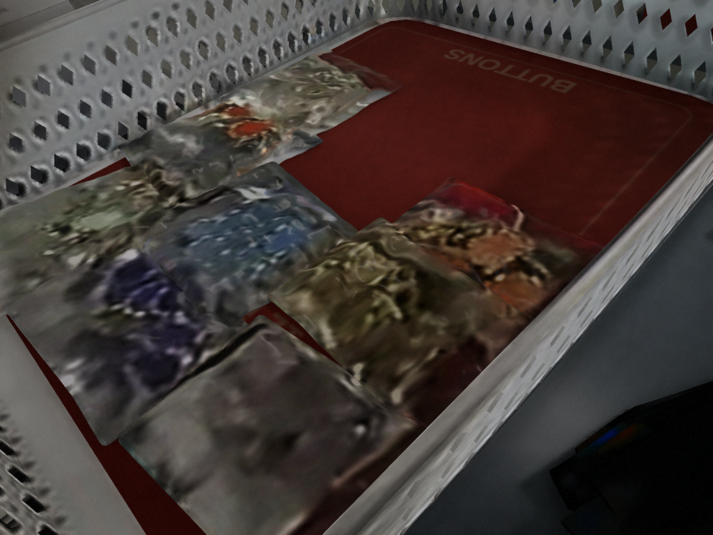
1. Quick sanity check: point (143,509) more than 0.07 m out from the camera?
yes
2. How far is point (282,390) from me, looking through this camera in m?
~0.165 m
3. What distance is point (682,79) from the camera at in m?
~0.263 m
